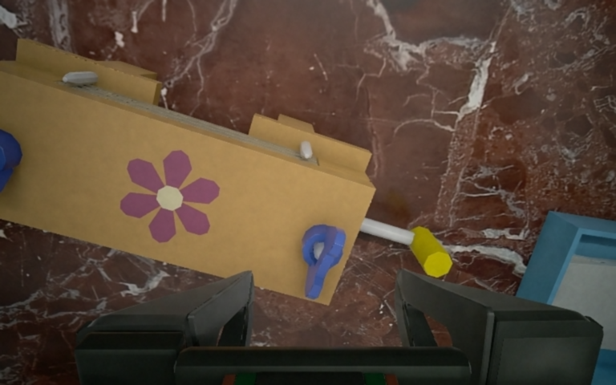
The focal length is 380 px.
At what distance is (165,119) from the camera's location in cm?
19.5

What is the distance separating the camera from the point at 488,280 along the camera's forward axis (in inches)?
12.39

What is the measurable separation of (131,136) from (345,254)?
12.8 cm

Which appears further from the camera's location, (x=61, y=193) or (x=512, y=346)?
(x=61, y=193)

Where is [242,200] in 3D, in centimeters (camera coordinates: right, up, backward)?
(-3.5, -0.4, -20.2)

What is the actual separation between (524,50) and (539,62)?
1.4cm

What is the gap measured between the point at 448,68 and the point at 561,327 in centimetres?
21.9

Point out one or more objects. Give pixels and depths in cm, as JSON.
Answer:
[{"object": "wing nut", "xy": [338, 239], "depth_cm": 17.8}, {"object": "flower press", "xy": [63, 70], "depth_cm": 21.0}]

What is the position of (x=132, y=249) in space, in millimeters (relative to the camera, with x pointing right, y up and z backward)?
(-96, -31, -209)

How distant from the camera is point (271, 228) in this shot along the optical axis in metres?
0.208

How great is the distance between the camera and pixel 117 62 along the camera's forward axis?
24.0 cm

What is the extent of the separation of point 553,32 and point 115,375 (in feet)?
1.004

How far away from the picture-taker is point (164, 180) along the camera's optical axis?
19.7 centimetres

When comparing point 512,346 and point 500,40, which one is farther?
point 500,40

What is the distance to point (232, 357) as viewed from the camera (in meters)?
0.067

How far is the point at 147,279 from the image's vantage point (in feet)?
0.992

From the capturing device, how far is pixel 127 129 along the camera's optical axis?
18.8 centimetres

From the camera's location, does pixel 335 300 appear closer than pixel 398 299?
No
